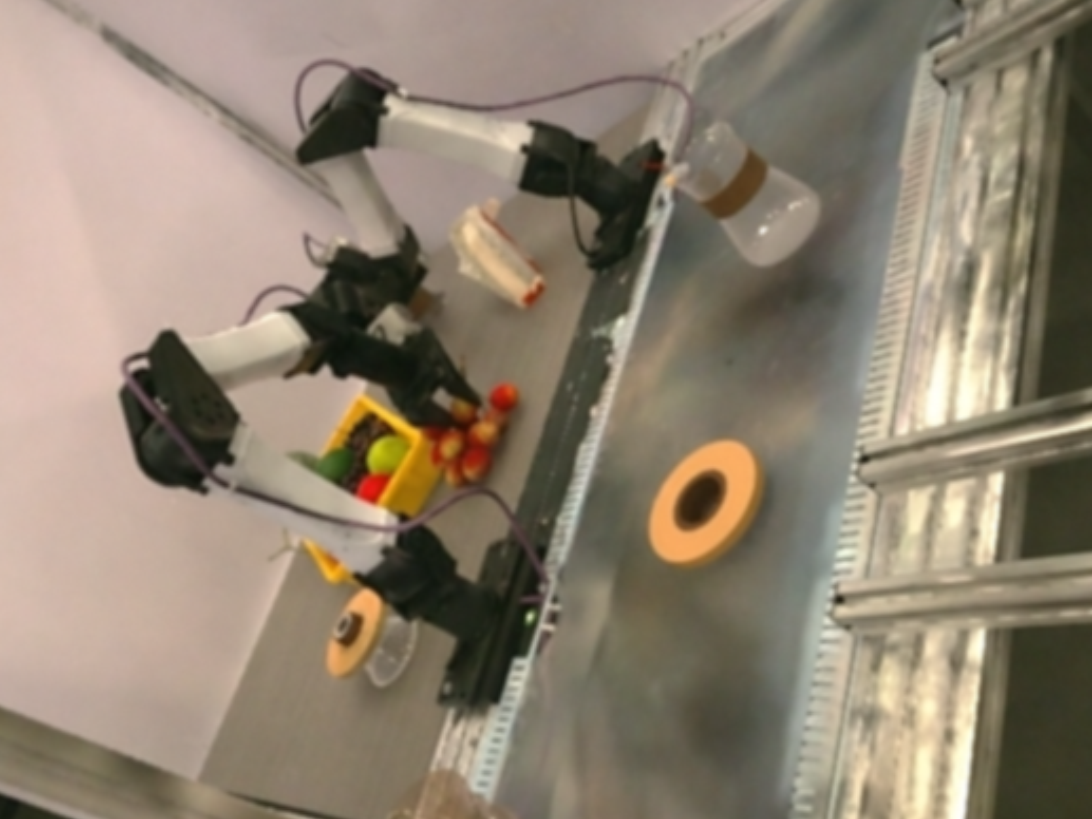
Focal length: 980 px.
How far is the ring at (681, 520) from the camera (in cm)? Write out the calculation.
Real size ≈ 11.8 cm
Edges: (668, 561), (744, 447)
Size in pixels = √((744 - 668)² + (561 - 447)²) = 137 px
Depth = focal length × real size / size in pixels = 980 × 11.8 / 137 = 84.4 cm
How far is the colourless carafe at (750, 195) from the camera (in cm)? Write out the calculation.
Real size ≈ 14.8 cm
Edges: (695, 140), (800, 245)
Size in pixels = √((800 - 695)² + (245 - 140)²) = 148 px
Depth = focal length × real size / size in pixels = 980 × 14.8 / 148 = 98.0 cm
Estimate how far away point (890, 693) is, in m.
0.649
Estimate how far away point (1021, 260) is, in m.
0.737
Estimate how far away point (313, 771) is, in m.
1.286
